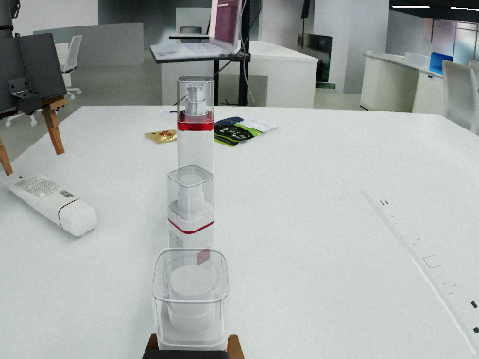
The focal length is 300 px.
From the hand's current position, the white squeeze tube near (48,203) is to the left.
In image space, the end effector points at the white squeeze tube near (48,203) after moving up.
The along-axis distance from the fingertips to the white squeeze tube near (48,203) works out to 183 mm.
